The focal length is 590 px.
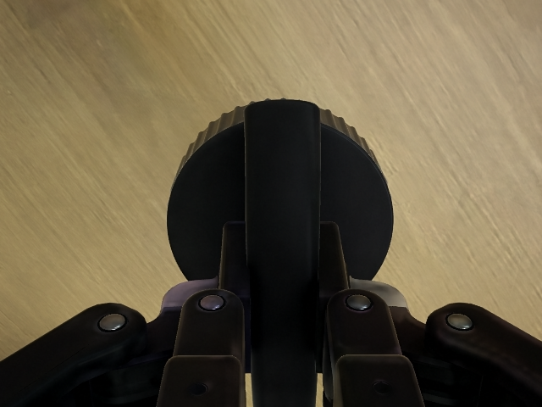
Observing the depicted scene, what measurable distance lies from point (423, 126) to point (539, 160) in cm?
7.6

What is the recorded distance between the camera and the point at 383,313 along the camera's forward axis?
0.11m

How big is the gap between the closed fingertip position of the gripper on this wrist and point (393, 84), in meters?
0.22

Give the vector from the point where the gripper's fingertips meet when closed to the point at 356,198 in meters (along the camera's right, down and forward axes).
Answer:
(0.022, -0.015, 0.011)

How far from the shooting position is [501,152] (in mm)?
363

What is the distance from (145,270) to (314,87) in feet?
0.54

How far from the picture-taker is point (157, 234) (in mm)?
387

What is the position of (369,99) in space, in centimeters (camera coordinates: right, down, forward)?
(5.9, -6.2, 35.2)

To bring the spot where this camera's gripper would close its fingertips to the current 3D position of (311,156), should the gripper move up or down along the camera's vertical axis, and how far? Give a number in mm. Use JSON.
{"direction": "up", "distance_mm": 24}

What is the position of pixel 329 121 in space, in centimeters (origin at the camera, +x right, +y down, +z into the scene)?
(1.7, -2.3, 17.0)

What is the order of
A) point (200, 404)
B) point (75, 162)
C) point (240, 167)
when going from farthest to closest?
point (75, 162) → point (240, 167) → point (200, 404)

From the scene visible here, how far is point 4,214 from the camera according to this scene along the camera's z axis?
15.09 inches

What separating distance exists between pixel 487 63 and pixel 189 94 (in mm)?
175

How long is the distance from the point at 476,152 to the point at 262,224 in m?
0.27

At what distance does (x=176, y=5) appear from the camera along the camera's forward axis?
33.4cm

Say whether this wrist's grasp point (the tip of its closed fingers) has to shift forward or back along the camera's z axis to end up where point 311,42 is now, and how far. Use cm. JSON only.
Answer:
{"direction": "forward", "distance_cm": 17.8}

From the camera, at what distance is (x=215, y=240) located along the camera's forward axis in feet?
0.58

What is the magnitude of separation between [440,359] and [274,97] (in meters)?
0.26

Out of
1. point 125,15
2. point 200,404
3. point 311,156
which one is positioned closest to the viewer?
point 200,404

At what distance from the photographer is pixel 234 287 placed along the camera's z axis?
4.92 inches

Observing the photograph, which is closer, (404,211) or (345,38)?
(345,38)

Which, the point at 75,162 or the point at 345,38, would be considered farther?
the point at 75,162

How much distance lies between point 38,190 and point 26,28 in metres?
0.10

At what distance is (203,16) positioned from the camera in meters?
0.34

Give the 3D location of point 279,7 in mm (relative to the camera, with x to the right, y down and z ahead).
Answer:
(5, -110, 333)

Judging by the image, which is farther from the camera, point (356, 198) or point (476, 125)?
point (476, 125)

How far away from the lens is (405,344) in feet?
0.37
